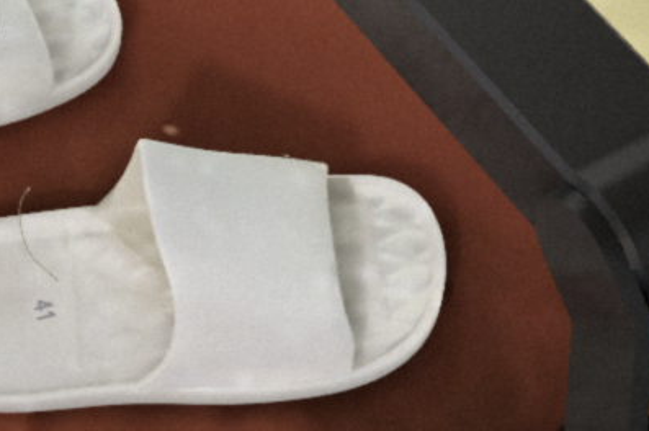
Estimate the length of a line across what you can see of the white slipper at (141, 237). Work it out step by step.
Physical span ≈ 10.5 cm
Edges: (138, 142), (148, 403)
Span in pixels = sqrt((148 - 138)^2 + (403 - 142)^2) = 261 px
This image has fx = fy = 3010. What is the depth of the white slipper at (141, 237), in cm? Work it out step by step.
Distance from the camera = focal length * physical span / span in pixels = 3010 * 10.5 / 261 = 121.1 cm
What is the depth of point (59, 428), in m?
1.189
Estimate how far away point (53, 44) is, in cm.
129.1
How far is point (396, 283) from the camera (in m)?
1.214
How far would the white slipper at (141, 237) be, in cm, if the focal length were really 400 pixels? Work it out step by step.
Distance from the camera = focal length * physical span / span in pixels = 400 * 10.5 / 261 = 16.1 cm
